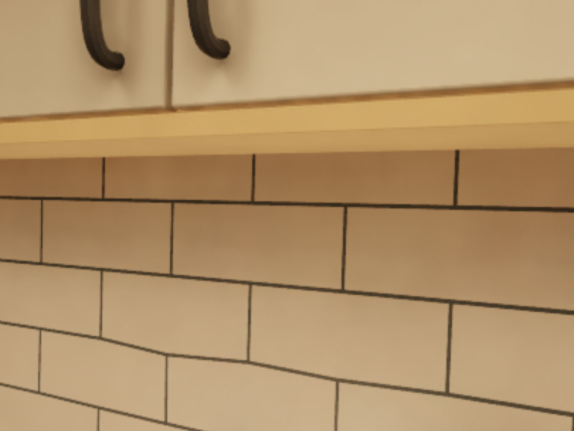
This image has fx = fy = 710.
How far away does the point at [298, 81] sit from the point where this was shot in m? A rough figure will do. 0.24m
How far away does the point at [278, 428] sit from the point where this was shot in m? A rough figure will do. 0.32m
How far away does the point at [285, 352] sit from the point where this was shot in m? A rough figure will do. 0.32m
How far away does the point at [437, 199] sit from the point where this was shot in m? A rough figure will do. 0.28m
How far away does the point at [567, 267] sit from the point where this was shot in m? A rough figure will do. 0.25m
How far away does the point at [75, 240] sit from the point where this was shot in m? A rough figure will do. 0.40m
